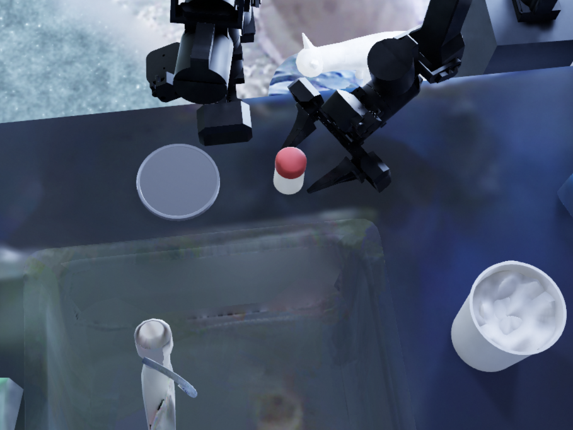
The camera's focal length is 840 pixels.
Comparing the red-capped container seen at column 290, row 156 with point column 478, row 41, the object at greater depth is point column 478, row 41.
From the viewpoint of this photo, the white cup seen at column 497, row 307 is 100.3 centimeters away.
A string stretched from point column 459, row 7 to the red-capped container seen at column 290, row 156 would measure 28.1 centimeters.
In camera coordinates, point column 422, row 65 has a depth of 109.5 centimeters.
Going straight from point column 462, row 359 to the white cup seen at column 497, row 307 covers 10.6 centimeters.
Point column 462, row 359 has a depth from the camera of 107.5 centimeters.
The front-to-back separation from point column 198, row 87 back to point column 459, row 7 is 15.2 centimeters.
